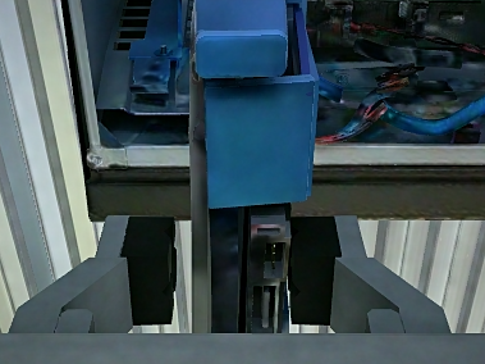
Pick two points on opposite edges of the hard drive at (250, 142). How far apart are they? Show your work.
Physical size: about 2.5 cm
Edges: (189, 145), (314, 140)
Size in pixels = sqrt((314 - 189)^2 + (145 - 140)^2) = 125 px
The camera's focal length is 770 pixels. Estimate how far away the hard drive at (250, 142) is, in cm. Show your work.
Depth = focal length * physical size / size in pixels = 770 * 2.5 / 125 = 15.4 cm
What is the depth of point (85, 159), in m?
0.330
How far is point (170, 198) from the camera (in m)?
0.341
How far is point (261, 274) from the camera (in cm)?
16.2
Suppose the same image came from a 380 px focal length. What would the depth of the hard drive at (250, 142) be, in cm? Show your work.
Depth = focal length * physical size / size in pixels = 380 * 2.5 / 125 = 7.6 cm
